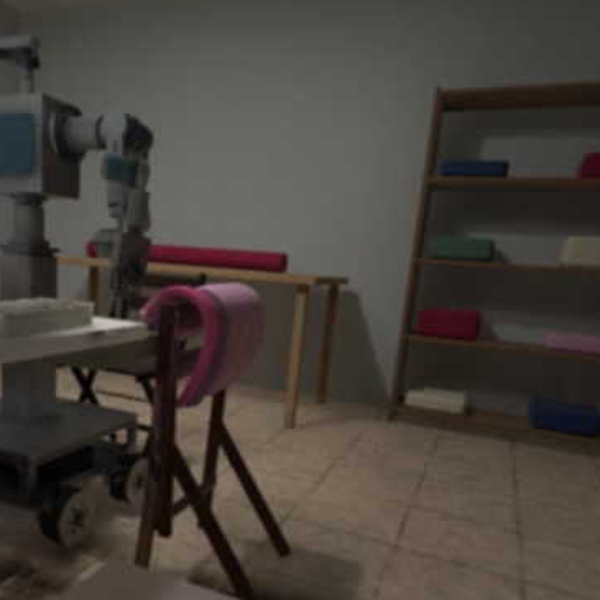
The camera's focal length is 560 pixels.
The distance from the camera to the long grey-green tray at pixel (68, 314) comes out to 1.1 m.
In this photo, of the dark brown chair at pixel (156, 497) and pixel (101, 119), the more distant one is pixel (101, 119).
The scene depth at the pink clothes at pixel (226, 308) is 1.5 m.
Out of pixel (119, 276) and pixel (33, 60), closest to the camera is pixel (119, 276).
